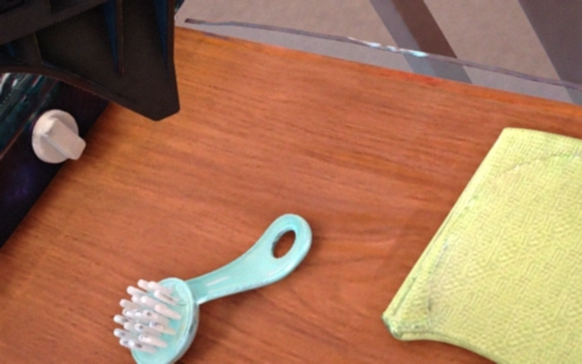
Say the depth of the turquoise scrub brush at 171,335.
=> The turquoise scrub brush at 171,335 lies at roughly 29.6 inches from the camera.
In this picture, how far from the camera is the surface at 451,282?
=> The photo places the surface at 451,282 at a depth of 27.8 inches.
Tell me the distance between the camera and the surface at 547,234.
=> Looking through the camera, the surface at 547,234 is about 27.5 inches away.
Report the point-to-point distance between the turquoise scrub brush at 171,335 and the surface at 184,325.
=> The Euclidean distance from the turquoise scrub brush at 171,335 to the surface at 184,325 measures 0.3 inches.
